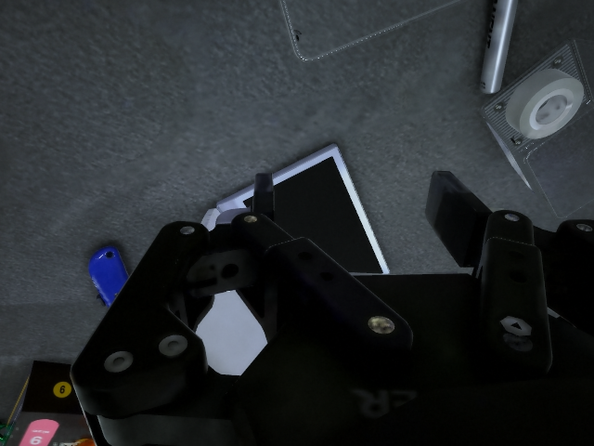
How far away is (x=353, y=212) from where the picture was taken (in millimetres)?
383

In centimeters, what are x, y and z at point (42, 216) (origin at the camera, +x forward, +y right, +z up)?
(31.5, -20.5, 0.6)

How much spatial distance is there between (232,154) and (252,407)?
0.887 ft

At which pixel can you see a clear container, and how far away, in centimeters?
(554,114), 28.7 centimeters

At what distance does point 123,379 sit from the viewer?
0.069m

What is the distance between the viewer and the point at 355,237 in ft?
1.334

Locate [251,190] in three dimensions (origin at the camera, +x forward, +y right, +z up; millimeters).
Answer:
(338, -38, 28)

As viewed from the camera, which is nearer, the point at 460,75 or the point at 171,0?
the point at 171,0

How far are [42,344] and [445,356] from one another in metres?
0.464

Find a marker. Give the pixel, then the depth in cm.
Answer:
(499, 12), 28.3 cm

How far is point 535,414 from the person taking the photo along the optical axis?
41 millimetres

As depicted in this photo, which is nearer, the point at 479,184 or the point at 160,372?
the point at 160,372

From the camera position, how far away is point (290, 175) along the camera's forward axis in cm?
33.8

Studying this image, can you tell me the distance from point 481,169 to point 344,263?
161 millimetres

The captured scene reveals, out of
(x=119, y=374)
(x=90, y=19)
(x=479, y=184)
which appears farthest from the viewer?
(x=479, y=184)

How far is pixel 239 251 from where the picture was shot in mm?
118

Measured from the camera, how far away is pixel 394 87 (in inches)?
12.42

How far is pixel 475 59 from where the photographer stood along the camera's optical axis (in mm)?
317

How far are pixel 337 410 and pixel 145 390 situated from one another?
1.34 inches
